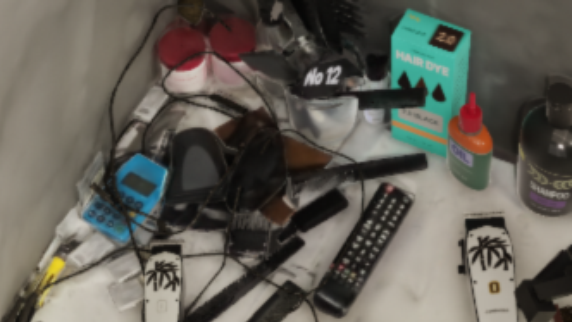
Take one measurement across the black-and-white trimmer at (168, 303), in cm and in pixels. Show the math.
Real size ≈ 4.4 cm
Endpoints: (144, 303), (184, 303)
Size in pixels = 184 - 144 = 40 px
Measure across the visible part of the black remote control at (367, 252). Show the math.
Real size ≈ 3.9 cm
Endpoints: (350, 242), (380, 261)
Size in pixels = √((380 - 350)² + (261 - 242)²) = 36 px
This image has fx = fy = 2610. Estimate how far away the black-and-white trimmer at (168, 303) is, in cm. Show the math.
Distance from the camera = focal length · real size / size in pixels = 2610 · 4.4 / 40 = 287.1 cm
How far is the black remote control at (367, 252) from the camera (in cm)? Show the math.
Distance from the camera = focal length · real size / size in pixels = 2610 · 3.9 / 36 = 282.8 cm
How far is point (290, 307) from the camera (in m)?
2.897
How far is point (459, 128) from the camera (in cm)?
289.1
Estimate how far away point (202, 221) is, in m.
2.966
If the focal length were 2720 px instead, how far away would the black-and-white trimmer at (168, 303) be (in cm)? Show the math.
Distance from the camera = focal length · real size / size in pixels = 2720 · 4.4 / 40 = 299.2 cm
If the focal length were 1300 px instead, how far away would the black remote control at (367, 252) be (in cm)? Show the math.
Distance from the camera = focal length · real size / size in pixels = 1300 · 3.9 / 36 = 140.8 cm
